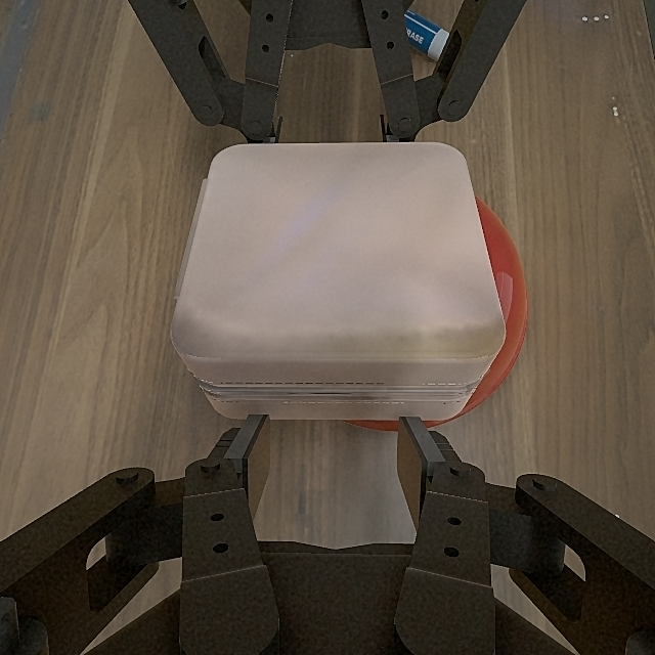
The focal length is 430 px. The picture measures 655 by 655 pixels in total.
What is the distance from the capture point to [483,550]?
0.235 ft

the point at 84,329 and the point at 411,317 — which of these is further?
the point at 84,329

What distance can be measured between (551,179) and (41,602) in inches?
12.91

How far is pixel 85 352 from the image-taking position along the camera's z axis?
259mm

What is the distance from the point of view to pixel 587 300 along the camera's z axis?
0.875 ft

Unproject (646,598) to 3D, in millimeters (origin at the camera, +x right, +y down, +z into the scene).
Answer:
(52, 45, 71)

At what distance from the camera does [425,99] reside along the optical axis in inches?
6.59

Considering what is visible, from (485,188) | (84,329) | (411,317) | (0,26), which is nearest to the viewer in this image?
(411,317)

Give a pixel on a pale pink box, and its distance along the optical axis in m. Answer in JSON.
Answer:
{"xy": [366, 289], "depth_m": 0.130}

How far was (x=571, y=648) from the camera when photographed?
0.708ft

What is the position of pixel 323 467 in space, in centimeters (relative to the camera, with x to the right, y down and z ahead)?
(-0.2, 7.7, 24.0)

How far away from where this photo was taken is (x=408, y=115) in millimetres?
167

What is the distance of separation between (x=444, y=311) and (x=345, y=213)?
1.91 inches

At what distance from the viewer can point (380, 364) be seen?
122 millimetres

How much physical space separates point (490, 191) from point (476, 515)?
0.255m

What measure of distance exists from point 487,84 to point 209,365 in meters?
0.304

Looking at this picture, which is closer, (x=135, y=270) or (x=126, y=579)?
(x=126, y=579)

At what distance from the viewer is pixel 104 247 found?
10.98 inches
